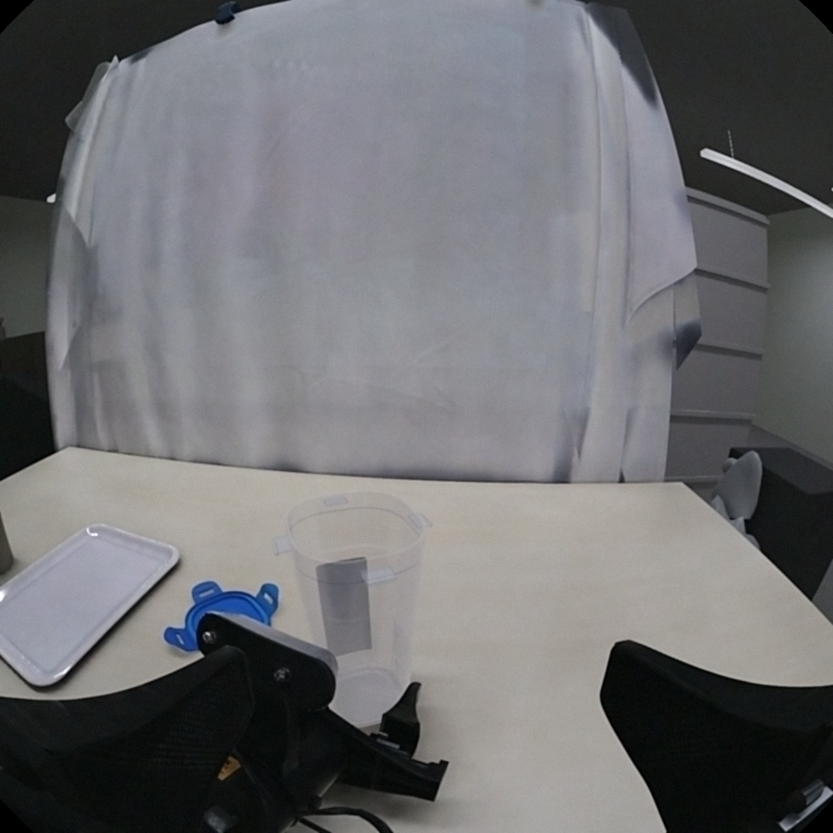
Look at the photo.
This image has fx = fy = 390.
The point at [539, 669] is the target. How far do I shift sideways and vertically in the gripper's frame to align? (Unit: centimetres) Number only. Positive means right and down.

[10.2, 14.3]

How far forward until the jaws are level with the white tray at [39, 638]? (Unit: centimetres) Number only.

12.5

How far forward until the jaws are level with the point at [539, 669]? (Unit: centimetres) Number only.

19.0

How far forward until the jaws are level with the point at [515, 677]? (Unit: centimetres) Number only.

18.4

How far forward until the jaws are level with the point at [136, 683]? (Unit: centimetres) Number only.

12.9

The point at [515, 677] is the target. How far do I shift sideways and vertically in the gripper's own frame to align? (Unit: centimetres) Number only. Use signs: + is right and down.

[7.9, 14.4]

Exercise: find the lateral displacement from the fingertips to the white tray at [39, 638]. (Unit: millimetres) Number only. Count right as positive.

-377

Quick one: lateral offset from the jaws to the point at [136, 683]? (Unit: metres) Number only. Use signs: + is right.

-0.239

